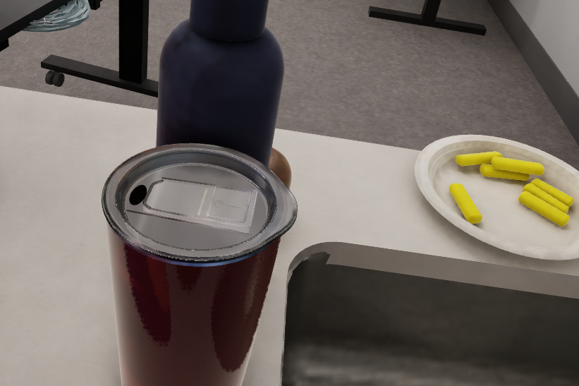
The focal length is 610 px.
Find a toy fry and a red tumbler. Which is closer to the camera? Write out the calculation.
Toy fry: at (517, 166), depth ≈ 59.5 cm
Red tumbler: at (166, 363), depth ≈ 29.8 cm
Depths: 29.8 < 59.5
Answer: red tumbler
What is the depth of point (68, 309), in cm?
39.7
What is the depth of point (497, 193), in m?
0.584
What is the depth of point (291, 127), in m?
2.244
